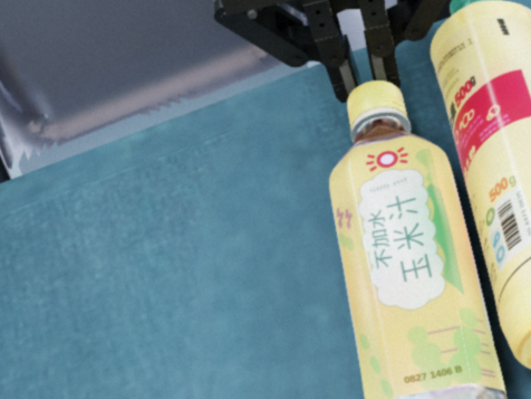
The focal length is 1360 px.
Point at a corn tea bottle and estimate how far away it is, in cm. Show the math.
Position in the image: (390, 219)
Edge pixels: (343, 269), (471, 248)
Size in the image = sqrt((471 - 343)^2 + (269 - 248)^2) = 130 px
Actual size: about 5.9 cm
Distance = focal length * actual size / size in the image = 1360 * 5.9 / 130 = 61.7 cm
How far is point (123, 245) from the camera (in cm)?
72.5
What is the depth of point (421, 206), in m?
0.622
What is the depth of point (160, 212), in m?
0.733
